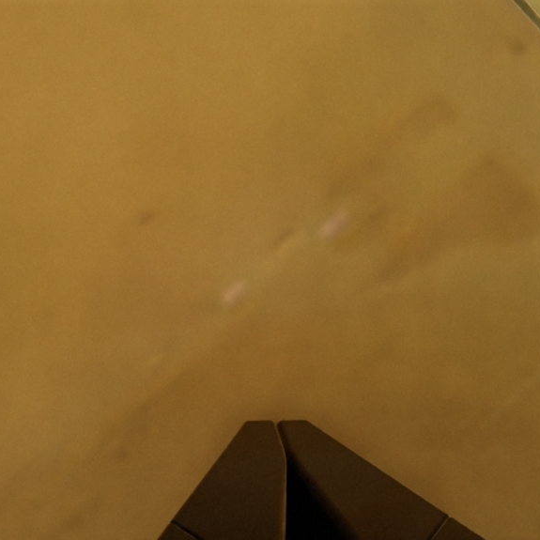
[request] left or right of the jaws: the spot at pixel (141, 99)
[reply] Left
[request] Going 8 cm along the direction the fingers point: short of the spot at pixel (482, 290) still?
[reply] Nope
[request] Is the spot at pixel (482, 290) on the left or right of the gripper as seen in the photo?
[reply] Right
